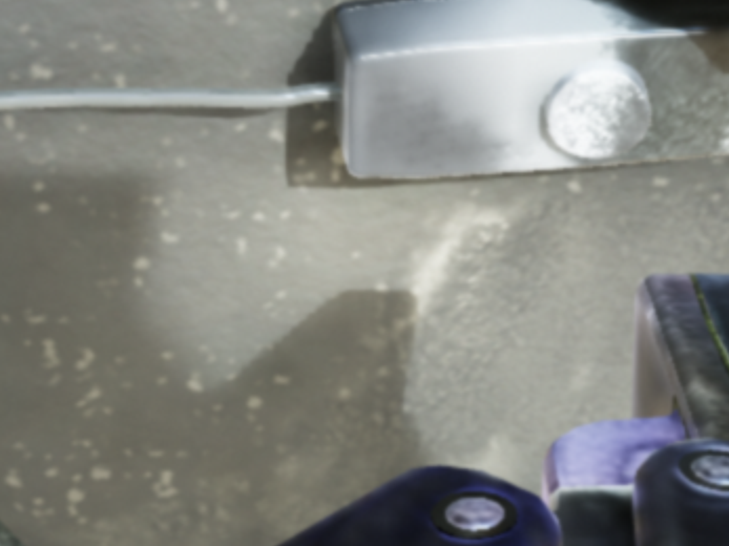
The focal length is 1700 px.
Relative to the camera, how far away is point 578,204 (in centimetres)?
22.4

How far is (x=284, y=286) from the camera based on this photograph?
22.4 cm

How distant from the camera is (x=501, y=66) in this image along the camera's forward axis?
191 mm

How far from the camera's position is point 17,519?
239 millimetres

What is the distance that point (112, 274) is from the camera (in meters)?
0.22

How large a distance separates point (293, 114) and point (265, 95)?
1.4 cm

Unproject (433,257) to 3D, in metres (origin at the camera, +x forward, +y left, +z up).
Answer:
(0.225, -0.009, 0.002)

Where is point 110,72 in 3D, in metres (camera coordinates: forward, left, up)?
(0.200, 0.030, 0.024)

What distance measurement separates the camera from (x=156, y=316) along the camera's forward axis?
22.3 cm

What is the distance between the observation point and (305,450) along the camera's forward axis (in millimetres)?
241

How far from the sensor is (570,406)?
24.3 centimetres

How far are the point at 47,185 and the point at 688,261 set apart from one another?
0.09 meters

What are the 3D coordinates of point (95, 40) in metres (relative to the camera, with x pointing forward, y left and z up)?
(0.197, 0.031, 0.027)

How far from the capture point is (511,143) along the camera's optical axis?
19.7cm
